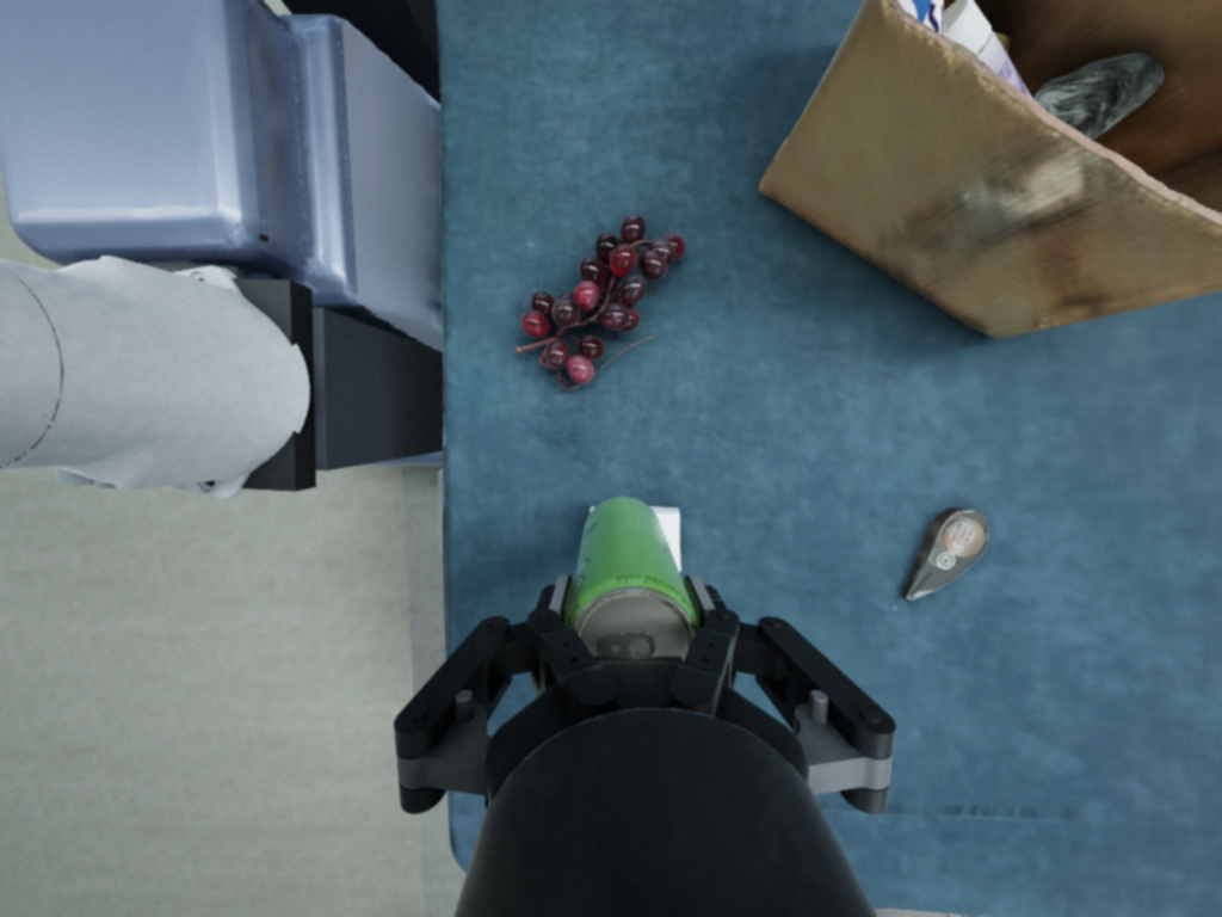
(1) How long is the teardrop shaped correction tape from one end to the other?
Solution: about 9.0 centimetres
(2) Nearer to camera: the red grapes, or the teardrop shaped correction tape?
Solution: the red grapes
